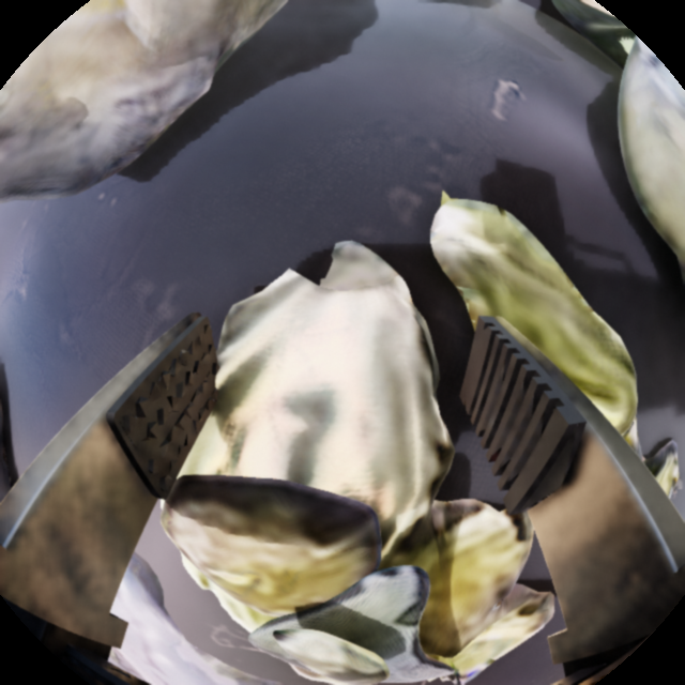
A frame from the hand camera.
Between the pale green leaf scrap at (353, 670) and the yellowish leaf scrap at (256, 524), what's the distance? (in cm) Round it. about 5 centimetres
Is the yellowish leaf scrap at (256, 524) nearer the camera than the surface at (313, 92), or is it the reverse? the yellowish leaf scrap at (256, 524)
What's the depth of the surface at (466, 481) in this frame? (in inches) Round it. about 3 inches
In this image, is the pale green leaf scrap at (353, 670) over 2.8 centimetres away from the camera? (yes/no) yes
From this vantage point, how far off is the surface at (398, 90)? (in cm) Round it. about 9 centimetres
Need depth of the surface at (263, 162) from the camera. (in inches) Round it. about 4 inches
